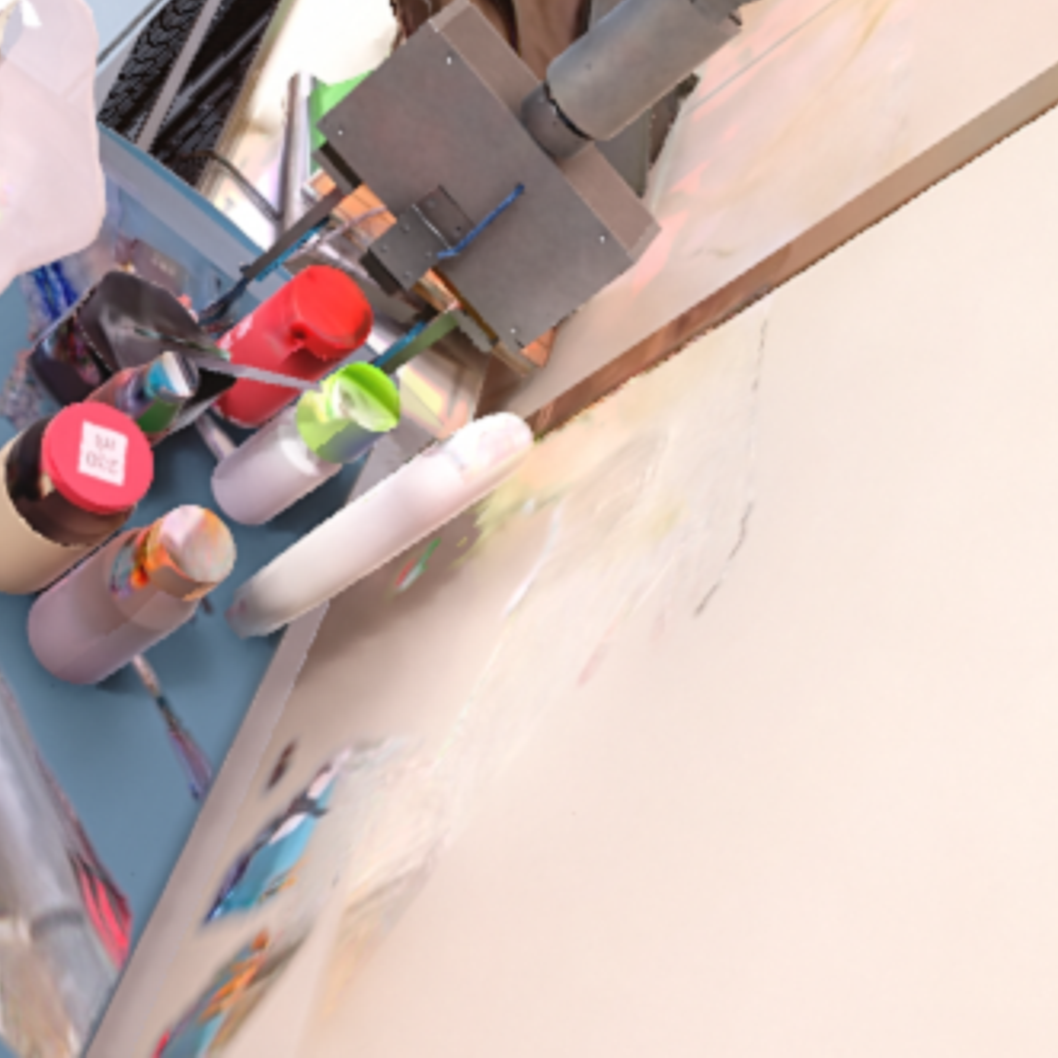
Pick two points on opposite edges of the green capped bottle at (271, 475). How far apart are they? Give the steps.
Real size: about 3.8 cm
Edges: (245, 441), (292, 501)
Size in the image = sqrt((292 - 245)^2 + (501 - 441)^2) = 76 px
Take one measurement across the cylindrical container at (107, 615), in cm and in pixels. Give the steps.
Real size: about 4.7 cm
Edges: (73, 570), (138, 654)
Size in the image = sqrt((138 - 73)^2 + (654 - 570)^2) = 106 px
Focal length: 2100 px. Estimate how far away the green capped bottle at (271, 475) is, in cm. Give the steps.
Distance from the camera = focal length * real size / size in the image = 2100 * 3.8 / 76 = 105.0 cm
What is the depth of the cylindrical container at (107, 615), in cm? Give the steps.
Distance from the camera = focal length * real size / size in the image = 2100 * 4.7 / 106 = 93.1 cm
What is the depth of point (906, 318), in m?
0.811
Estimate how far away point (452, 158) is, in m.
0.965
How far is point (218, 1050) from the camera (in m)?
0.878
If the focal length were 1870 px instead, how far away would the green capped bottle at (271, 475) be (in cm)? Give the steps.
Distance from the camera = focal length * real size / size in the image = 1870 * 3.8 / 76 = 93.5 cm
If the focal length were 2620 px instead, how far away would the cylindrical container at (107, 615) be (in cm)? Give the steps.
Distance from the camera = focal length * real size / size in the image = 2620 * 4.7 / 106 = 116.2 cm
